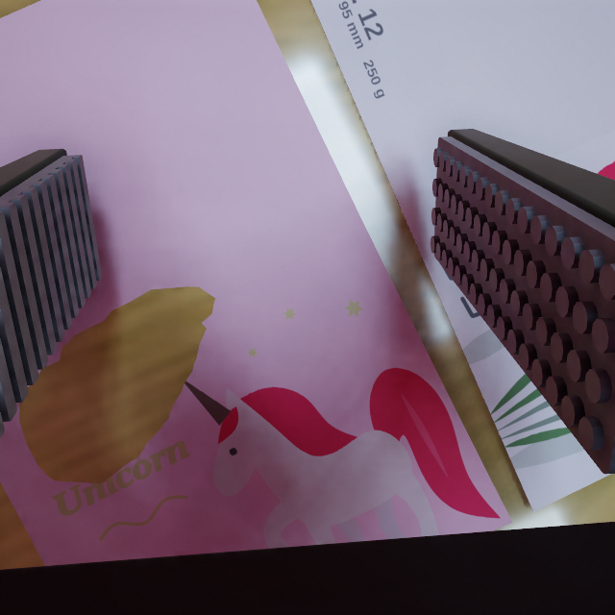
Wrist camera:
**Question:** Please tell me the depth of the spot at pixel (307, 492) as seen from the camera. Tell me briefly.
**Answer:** About 14.6 centimeters.

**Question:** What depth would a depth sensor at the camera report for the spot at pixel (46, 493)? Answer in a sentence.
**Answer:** The depth is 14.6 centimeters.

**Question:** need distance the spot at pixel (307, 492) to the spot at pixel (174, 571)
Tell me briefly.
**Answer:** 12.7 centimeters

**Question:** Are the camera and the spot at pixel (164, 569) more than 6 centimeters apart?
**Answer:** No.

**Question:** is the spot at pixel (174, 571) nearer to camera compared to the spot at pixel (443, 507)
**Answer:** Yes.

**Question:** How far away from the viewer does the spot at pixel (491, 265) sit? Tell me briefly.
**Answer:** 9.1 centimeters or so.

